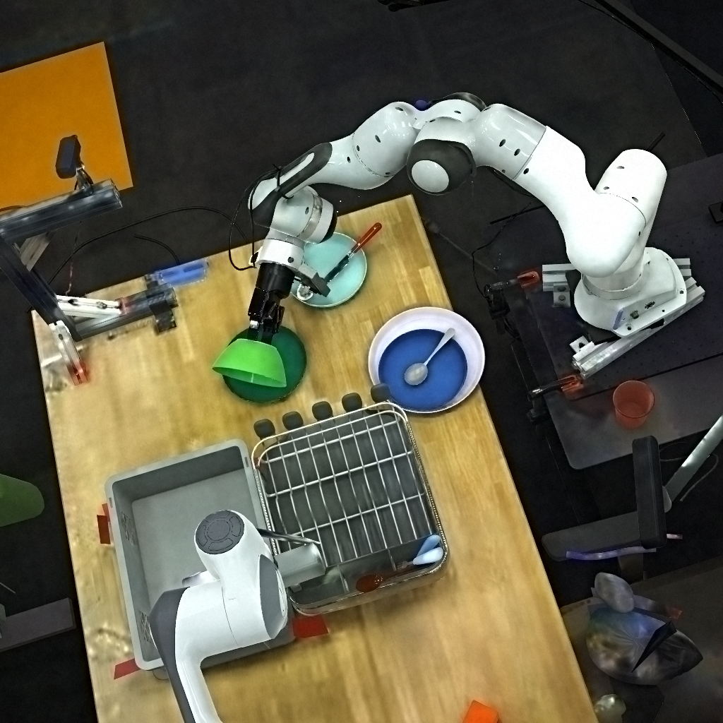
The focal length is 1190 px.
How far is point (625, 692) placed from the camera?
2359mm

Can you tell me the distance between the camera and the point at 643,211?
6.847 ft

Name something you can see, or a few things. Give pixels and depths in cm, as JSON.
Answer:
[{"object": "bright green bowl", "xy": [260, 355], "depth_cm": 239.8}, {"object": "grey dish rack", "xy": [318, 464], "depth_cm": 241.5}, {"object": "brown spoon", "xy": [361, 584], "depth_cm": 211.6}, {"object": "red cup", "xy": [637, 407], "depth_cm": 239.2}]

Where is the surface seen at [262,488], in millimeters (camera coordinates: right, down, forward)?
(-195, 250, 2344)

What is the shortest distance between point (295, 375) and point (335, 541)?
38.9 cm

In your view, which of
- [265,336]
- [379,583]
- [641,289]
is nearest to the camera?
[379,583]

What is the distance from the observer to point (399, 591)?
2.238 m

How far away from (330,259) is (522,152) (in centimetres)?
69.1

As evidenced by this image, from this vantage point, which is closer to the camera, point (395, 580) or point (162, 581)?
point (395, 580)

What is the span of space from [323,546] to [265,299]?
0.508m

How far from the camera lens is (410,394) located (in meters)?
2.471

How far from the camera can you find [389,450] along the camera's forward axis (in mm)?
2376

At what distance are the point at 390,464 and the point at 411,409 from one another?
0.427ft

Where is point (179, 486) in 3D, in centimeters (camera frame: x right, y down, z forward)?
(-37.4, 25.8, 245.3)

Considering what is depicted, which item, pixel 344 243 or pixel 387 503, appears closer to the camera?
pixel 387 503

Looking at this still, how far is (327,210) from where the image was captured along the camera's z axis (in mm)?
2400

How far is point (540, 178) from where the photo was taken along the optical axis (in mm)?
2070

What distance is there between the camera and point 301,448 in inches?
95.96
